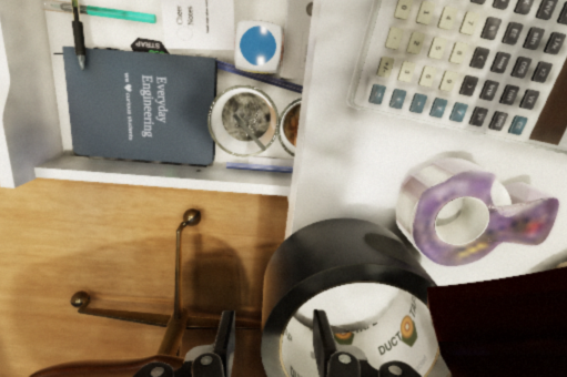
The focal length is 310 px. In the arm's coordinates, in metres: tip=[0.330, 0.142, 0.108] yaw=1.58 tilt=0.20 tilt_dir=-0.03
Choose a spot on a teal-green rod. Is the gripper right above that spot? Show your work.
Teal-green rod: pixel (115, 14)
Where the gripper would land: (273, 288)
Offset right in the image: about -0.183 m
Offset up in the image: about 0.199 m
Image right, in the arm's axes = (cos(yaw), sin(yaw)) = (cos(1.58), sin(1.58)) = (-0.009, 1.000)
Image up, in the arm's axes = (-sin(yaw), cos(yaw)) = (-1.000, -0.009)
Move = offset right * image right + offset up * image up = -0.183 * (-0.009, 1.000) + 0.199 * (-1.000, -0.009) = (-0.197, -0.185) m
Goal = tip + move = (0.330, 0.142) + (-0.197, -0.185) = (0.133, -0.043) m
Length of the move = sqrt((-0.197)^2 + (-0.185)^2) = 0.270 m
Lined up (within 0.02 m)? 0.270 >= 0.02, so no
